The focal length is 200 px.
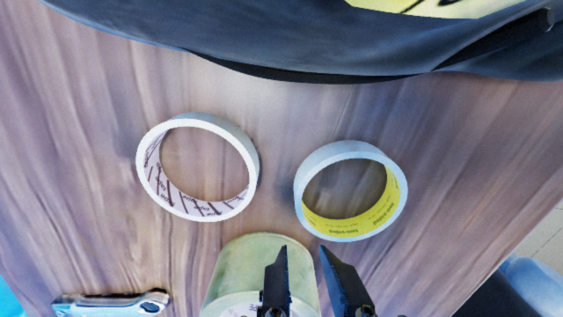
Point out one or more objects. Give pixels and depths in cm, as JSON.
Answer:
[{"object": "white tape roll", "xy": [383, 219], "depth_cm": 18.3}]

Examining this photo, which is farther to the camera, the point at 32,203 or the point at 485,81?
the point at 32,203

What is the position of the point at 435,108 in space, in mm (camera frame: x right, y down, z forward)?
(123, -40, 159)

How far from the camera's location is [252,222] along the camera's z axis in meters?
0.21

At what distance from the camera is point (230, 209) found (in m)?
0.18

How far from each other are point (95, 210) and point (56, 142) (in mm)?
76

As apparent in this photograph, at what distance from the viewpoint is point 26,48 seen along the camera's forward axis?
0.468ft

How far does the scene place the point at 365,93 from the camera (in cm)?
15.5

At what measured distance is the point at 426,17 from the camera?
4.7 cm

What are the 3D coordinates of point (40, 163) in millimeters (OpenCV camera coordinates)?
(-222, 4, 183)

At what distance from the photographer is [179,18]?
6.7 centimetres

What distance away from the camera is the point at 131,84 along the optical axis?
6.02 inches

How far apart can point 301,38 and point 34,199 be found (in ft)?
0.99

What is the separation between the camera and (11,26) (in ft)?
0.45

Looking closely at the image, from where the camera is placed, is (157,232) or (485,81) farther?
(157,232)

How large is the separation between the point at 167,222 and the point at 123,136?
9.8cm

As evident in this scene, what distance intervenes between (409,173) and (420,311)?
237 mm

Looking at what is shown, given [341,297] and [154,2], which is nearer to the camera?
[154,2]
